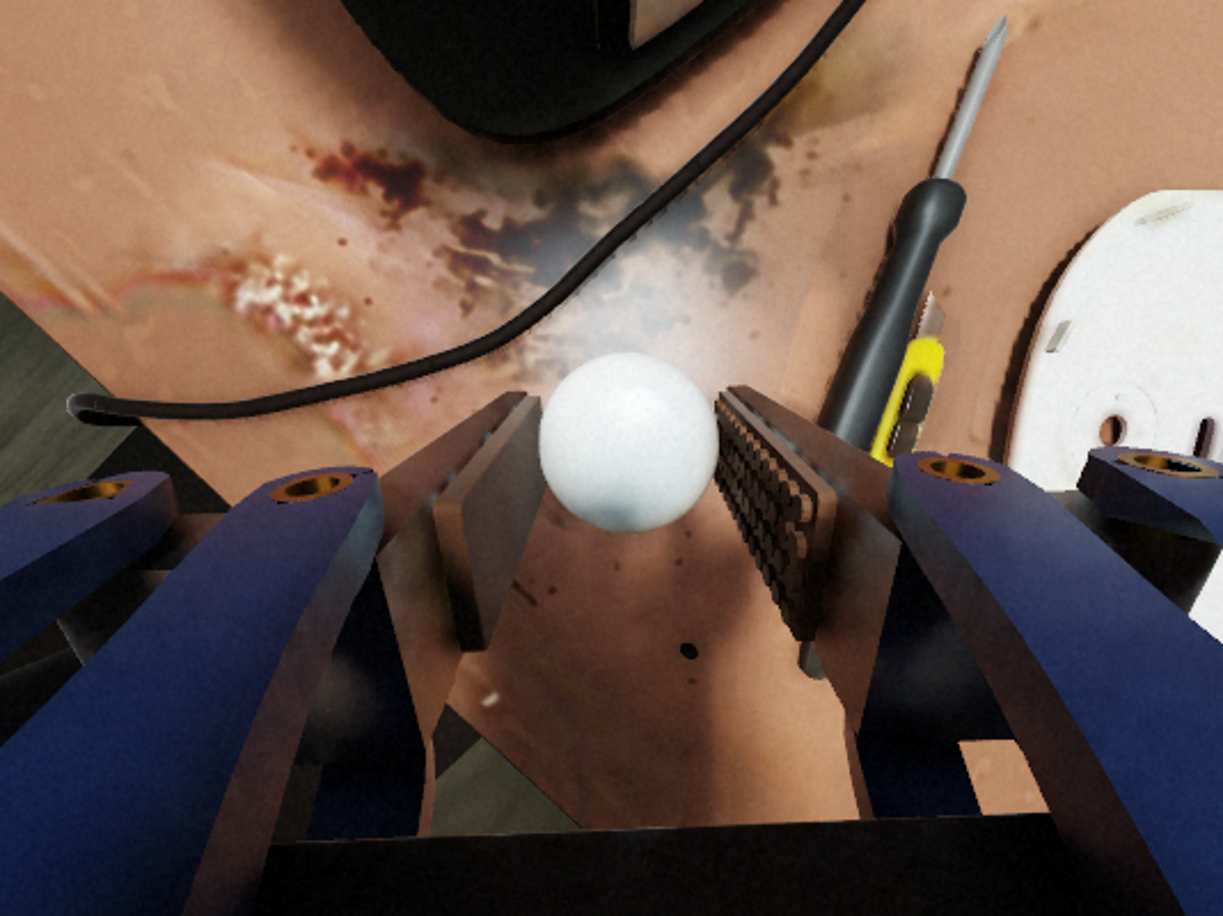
narrower than 50 millimetres, the white knob?
Answer:
Yep.
